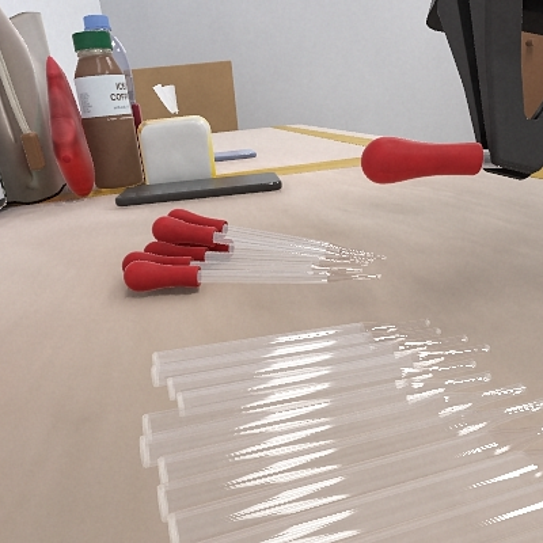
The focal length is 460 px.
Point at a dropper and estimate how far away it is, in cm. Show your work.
Location: (444, 160)
Endpoints: (361, 160), (491, 160)
Apparent span = 491 - 361 = 130 px
Actual span ≈ 4.1 cm
Depth = focal length × actual span / apparent span = 460 × 4.1 / 130 = 14.5 cm
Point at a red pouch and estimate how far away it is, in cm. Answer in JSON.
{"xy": [64, 132], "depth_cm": 47.5}
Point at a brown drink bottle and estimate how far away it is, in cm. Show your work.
Location: (91, 83)
Endpoints: (94, 49), (119, 188)
Apparent span = √((119 - 94)² + (188 - 49)²) = 141 px
Actual span ≈ 15.4 cm
Depth = focal length × actual span / apparent span = 460 × 15.4 / 141 = 50.2 cm
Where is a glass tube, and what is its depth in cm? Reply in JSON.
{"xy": [454, 520], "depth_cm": 8.3}
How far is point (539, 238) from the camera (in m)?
0.247
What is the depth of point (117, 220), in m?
0.390
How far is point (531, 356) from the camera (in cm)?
14.4
